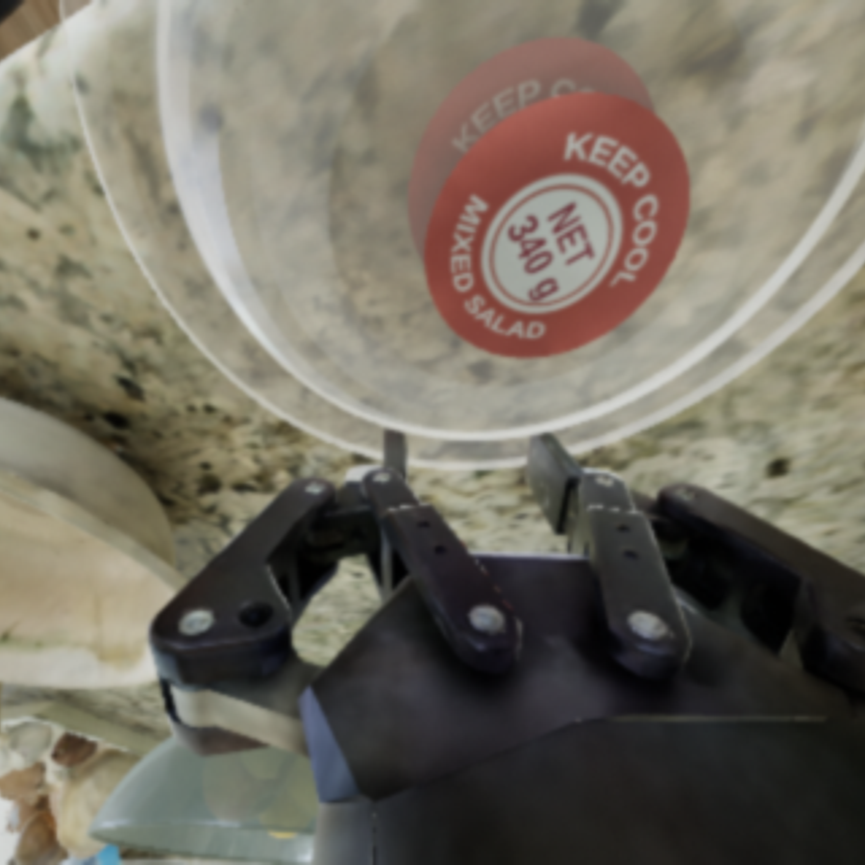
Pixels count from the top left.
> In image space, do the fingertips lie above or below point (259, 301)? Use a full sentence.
The fingertips appear below point (259, 301) in the photo.
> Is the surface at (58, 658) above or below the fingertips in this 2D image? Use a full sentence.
The surface at (58, 658) appears below the fingertips in the 2D image.
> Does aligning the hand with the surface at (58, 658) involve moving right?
no
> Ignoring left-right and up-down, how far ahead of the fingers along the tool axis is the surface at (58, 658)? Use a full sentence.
Ignoring sideways offset, the surface at (58, 658) is ahead of the fingertips along the gripper's pointing direction by 1.5 centimeters.
